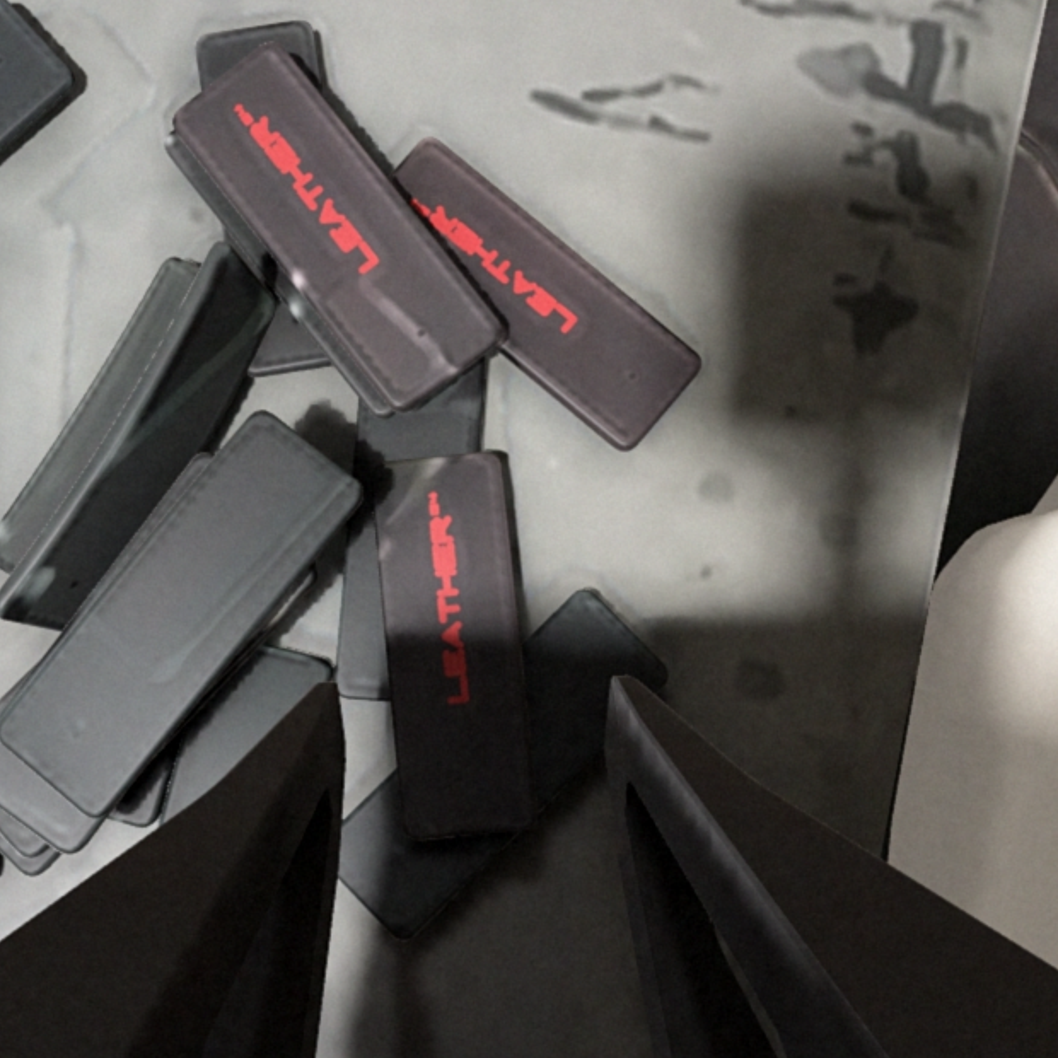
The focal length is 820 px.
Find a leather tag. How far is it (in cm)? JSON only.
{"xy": [482, 686], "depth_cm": 13.7}
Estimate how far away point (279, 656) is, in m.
0.141
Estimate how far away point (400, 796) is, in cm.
13.6
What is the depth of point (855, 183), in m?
0.150
